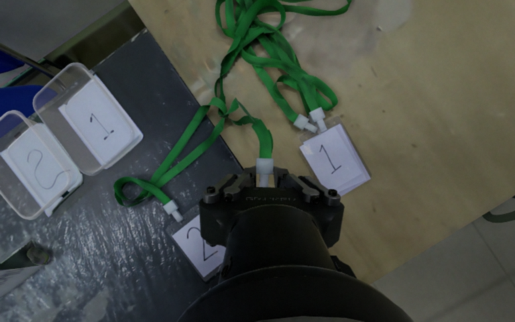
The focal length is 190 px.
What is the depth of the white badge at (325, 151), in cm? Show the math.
Actual span ~ 14.0 cm
Opposite edges: (305, 116), (347, 188)
Span in pixels = sqrt((347 - 305)**2 + (188 - 116)**2) = 83 px
Depth = focal length * actual span / span in pixels = 190 * 14.0 / 83 = 32.0 cm
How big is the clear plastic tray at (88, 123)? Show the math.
Actual span ~ 17.3 cm
Opposite edges: (52, 78), (118, 160)
Span in pixels = sqrt((118 - 52)**2 + (160 - 78)**2) = 105 px
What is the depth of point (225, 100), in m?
0.336
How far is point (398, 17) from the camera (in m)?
0.318
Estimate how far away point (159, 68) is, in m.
0.342
